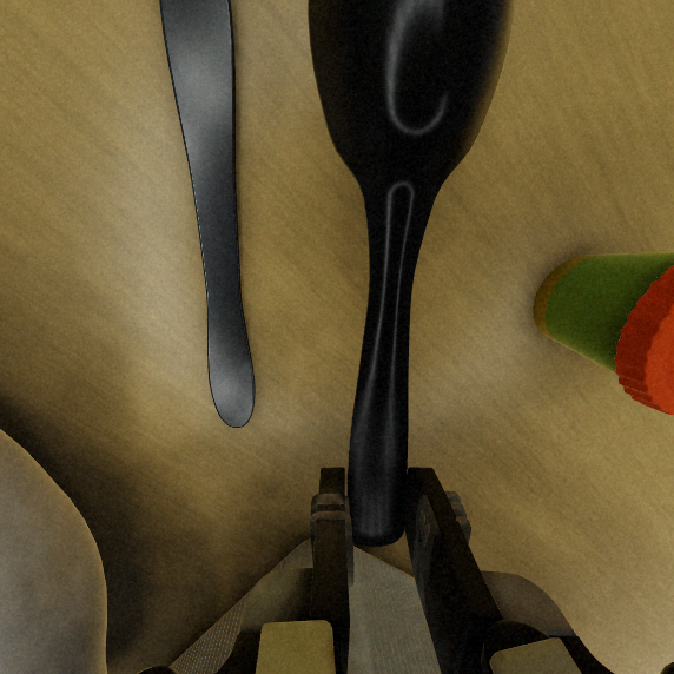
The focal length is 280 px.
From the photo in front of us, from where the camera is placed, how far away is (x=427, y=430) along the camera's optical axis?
145 millimetres

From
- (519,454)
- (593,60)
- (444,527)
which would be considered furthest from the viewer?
(519,454)

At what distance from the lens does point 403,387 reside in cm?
7.2

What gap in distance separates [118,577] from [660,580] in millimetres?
378

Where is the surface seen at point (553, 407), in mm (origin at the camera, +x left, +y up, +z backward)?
(-112, -37, -146)

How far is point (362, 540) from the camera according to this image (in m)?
0.082

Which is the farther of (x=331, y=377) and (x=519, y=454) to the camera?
(x=519, y=454)

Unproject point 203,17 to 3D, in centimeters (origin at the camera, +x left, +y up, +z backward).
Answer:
(3.9, 9.3, -8.9)

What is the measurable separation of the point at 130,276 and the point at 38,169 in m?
0.041

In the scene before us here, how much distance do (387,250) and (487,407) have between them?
119 mm

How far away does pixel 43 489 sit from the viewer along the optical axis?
111 mm

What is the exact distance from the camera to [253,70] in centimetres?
9.6

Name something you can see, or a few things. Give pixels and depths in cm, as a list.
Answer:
- black spoon (389,63): 4.4 cm
- black knife (205,48): 9.1 cm

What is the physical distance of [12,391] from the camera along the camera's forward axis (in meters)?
0.123

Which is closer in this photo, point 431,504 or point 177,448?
point 431,504

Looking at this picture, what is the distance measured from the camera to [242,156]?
0.102 meters

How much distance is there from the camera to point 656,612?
0.712ft

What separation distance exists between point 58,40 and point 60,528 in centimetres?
16.9
